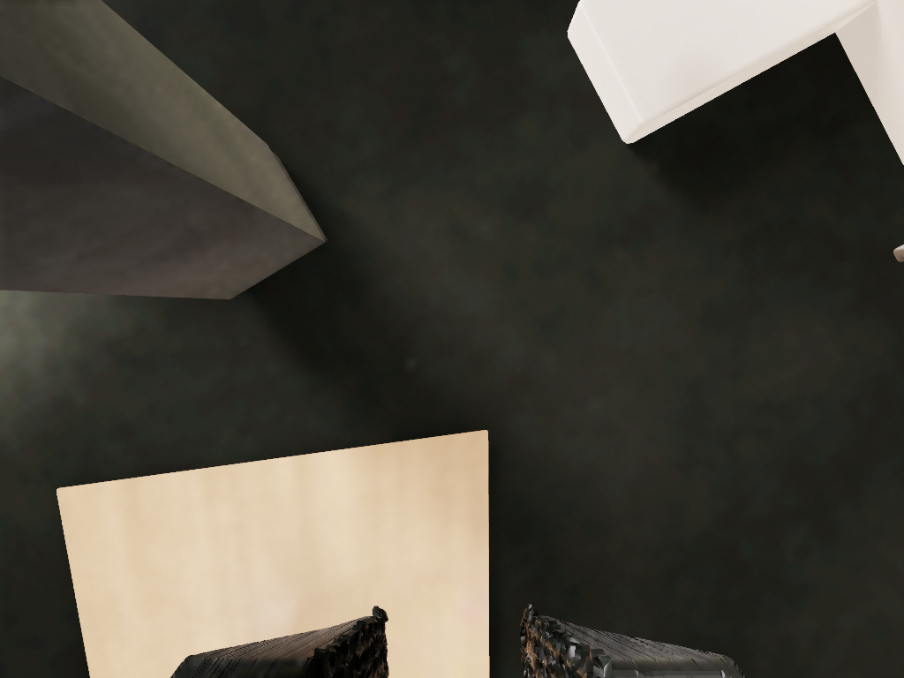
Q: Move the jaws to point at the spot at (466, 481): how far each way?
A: 0.005 metres right, 0.013 metres up.
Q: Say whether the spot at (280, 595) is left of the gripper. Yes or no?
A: Yes.
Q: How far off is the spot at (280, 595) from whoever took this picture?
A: 0.265 metres.
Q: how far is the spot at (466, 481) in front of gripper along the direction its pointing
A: 0.097 metres.
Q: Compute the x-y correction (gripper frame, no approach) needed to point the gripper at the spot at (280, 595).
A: 0.068 metres left, 0.032 metres down.
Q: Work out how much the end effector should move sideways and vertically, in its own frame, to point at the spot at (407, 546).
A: 0.018 metres left, 0.013 metres down.
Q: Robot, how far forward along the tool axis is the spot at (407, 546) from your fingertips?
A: 0.097 metres.
